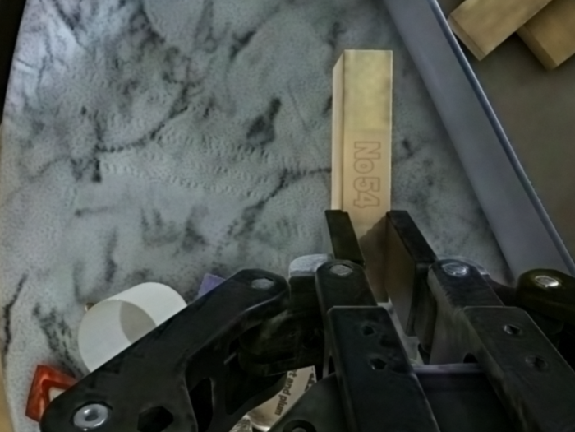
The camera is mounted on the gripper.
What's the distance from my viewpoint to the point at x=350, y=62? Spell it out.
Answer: One hundred sixty-two millimetres.
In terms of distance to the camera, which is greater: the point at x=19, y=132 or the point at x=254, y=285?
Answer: The point at x=19, y=132.
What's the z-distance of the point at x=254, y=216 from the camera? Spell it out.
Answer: Three hundred twelve millimetres.
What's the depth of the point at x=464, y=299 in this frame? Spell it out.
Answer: One hundred fourteen millimetres.
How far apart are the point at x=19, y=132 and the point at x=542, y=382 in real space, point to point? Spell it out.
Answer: Three hundred twenty-eight millimetres.
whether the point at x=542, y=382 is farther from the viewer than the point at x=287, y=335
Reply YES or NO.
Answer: NO.
